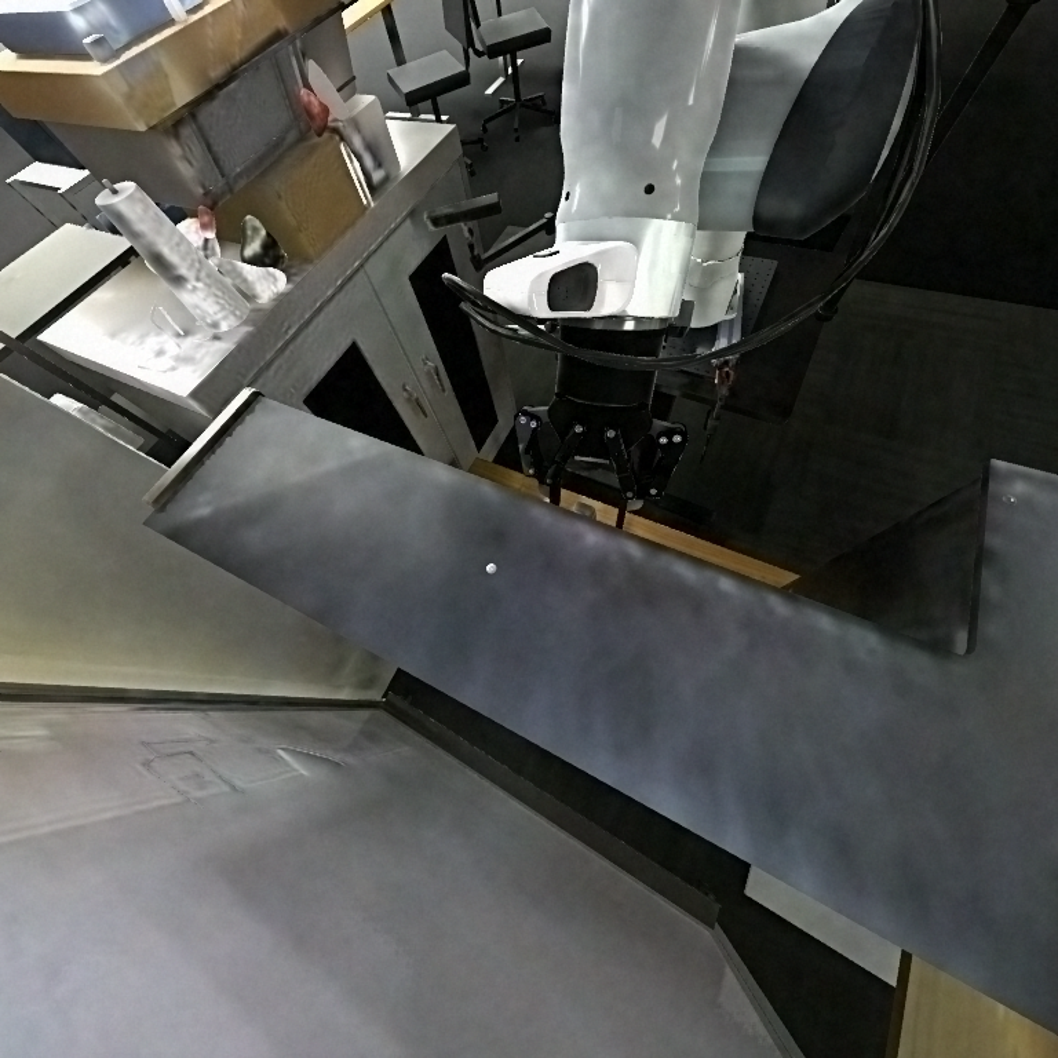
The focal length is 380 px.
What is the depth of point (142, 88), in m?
0.498
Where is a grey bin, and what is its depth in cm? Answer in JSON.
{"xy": [189, 138], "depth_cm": 55.5}
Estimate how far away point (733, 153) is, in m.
0.231
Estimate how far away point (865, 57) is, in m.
0.191
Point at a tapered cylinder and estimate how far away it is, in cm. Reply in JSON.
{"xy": [190, 272], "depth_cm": 61.5}
